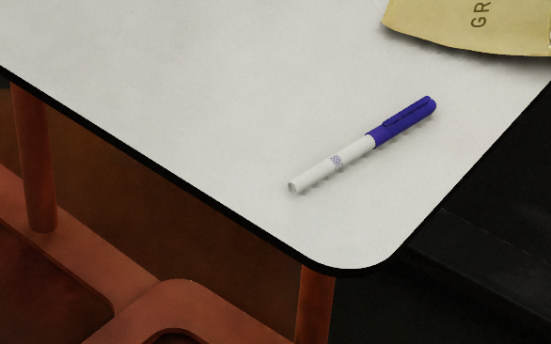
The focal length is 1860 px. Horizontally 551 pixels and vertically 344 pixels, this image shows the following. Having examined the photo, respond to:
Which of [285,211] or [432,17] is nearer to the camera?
[285,211]

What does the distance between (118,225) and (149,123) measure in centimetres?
80.9

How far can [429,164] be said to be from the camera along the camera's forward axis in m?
1.30

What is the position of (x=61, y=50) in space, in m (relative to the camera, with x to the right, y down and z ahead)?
(-0.155, -0.088, 1.347)

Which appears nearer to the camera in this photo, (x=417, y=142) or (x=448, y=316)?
(x=417, y=142)

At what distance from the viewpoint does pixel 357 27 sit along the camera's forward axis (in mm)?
1398

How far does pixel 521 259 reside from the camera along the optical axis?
6.570 feet

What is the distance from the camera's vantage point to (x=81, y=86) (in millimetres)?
1323

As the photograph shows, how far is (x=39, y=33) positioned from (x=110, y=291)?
70.1 cm

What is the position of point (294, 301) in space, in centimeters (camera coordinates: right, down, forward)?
(2.1, 14.2, 204.2)

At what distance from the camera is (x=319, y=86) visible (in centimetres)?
134.8

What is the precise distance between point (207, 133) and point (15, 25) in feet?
0.57

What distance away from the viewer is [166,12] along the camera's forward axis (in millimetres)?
1388

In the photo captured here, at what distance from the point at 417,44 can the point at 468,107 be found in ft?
0.24

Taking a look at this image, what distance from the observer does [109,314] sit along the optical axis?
2.01 meters

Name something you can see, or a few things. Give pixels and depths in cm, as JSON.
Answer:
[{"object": "marker", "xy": [326, 167], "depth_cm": 127.8}]

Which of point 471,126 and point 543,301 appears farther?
point 543,301

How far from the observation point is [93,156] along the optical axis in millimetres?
2177
